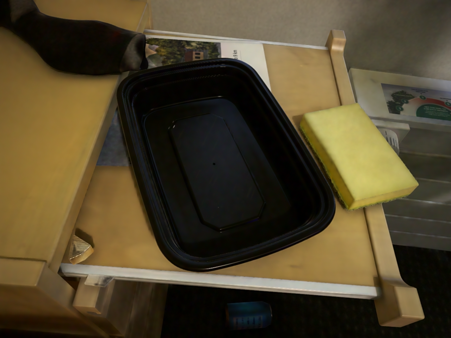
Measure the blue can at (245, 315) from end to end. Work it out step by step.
True size ≈ 13.0 cm
Opposite edges: (224, 317), (271, 313)
Apparent size = sqrt((271 - 224)^2 + (317 - 313)^2) = 47 px
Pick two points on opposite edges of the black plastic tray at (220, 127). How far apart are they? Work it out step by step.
True size ≈ 15.3 cm
Opposite edges: (137, 184), (298, 132)
Apparent size = sqrt((298 - 137)^2 + (184 - 132)^2) = 169 px
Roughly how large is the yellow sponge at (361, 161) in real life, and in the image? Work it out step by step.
True size ≈ 11.6 cm
Opposite edges: (332, 108), (385, 202)
Apparent size = sqrt((385 - 332)^2 + (202 - 108)^2) = 108 px
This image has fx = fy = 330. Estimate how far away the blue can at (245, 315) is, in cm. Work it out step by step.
Depth = focal length * true size / apparent size = 330 * 13.0 / 47 = 91.3 cm
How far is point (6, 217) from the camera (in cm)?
24.7
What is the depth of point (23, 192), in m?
0.26
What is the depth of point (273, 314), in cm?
91.8
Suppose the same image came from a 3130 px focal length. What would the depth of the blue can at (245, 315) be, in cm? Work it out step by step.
Depth = focal length * true size / apparent size = 3130 * 13.0 / 47 = 865.7 cm
